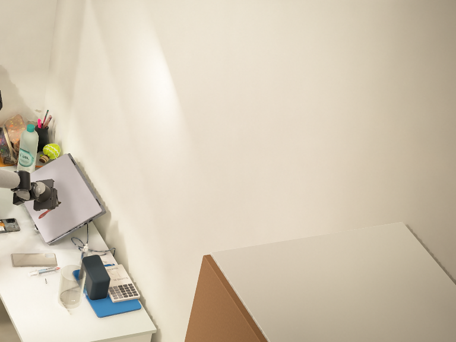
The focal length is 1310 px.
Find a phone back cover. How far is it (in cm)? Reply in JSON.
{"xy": [37, 259], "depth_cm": 452.9}
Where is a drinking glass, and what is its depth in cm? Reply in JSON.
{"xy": [75, 274], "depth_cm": 437.2}
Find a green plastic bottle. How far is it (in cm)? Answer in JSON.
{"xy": [28, 159], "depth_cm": 485.4}
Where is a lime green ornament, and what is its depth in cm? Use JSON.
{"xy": [52, 151], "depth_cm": 499.9}
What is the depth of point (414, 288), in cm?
282.7
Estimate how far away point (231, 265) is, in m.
2.776
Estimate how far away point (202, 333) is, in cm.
284.2
